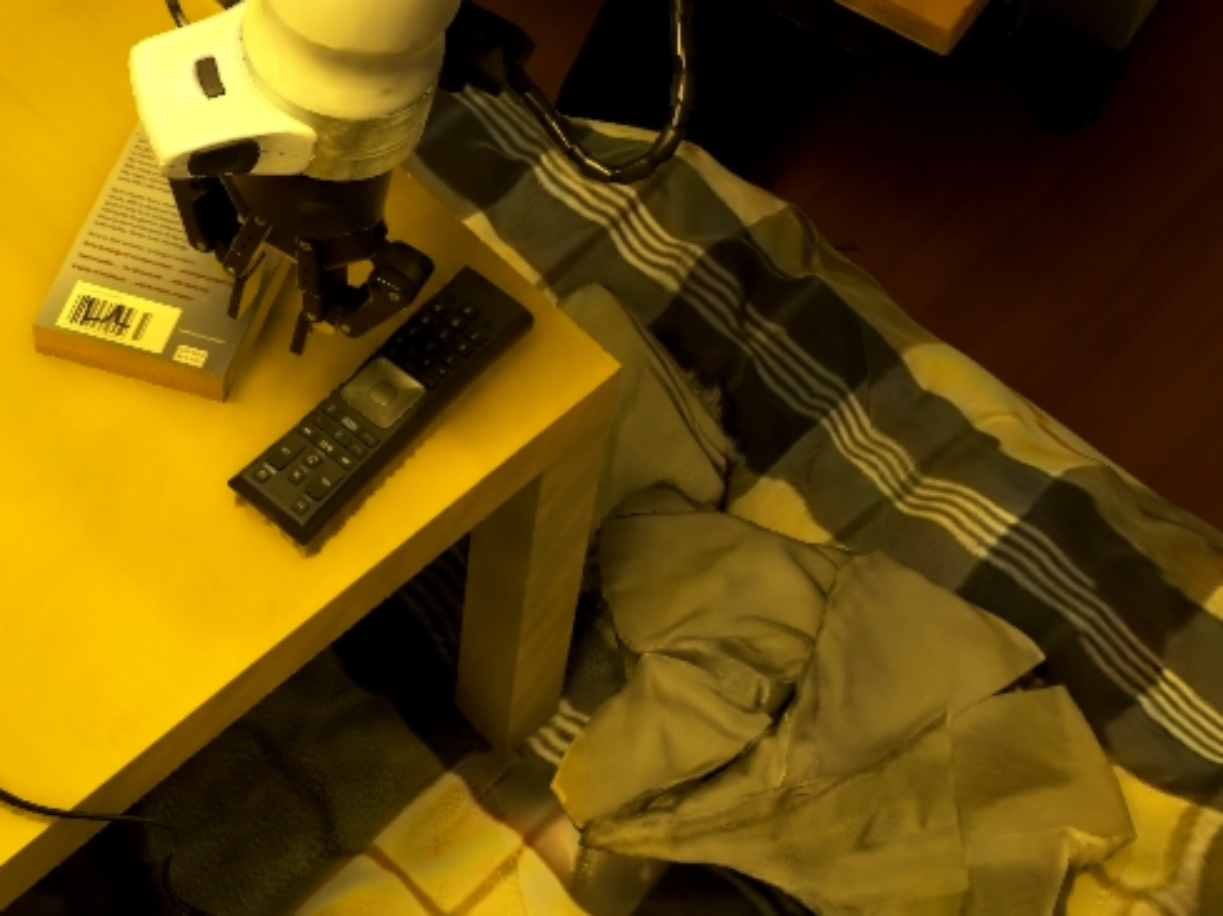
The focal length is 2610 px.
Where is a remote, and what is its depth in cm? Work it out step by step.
Pixel: (323, 471)
Opposite edges: (353, 370), (416, 437)
Apparent size = sqrt((416 - 353)^2 + (437 - 370)^2) = 92 px
Actual size: about 4.8 cm
Depth = focal length * actual size / apparent size = 2610 * 4.8 / 92 = 136.2 cm
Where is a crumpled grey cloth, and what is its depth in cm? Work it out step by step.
Pixel: (729, 709)
Opposite edges: (625, 668), (1130, 813)
Apparent size = sqrt((1130 - 625)^2 + (813 - 668)^2) = 525 px
Actual size: about 33.3 cm
Depth = focal length * actual size / apparent size = 2610 * 33.3 / 525 = 165.5 cm
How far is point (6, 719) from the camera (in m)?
1.274
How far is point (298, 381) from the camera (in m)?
1.382
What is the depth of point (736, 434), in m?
1.823
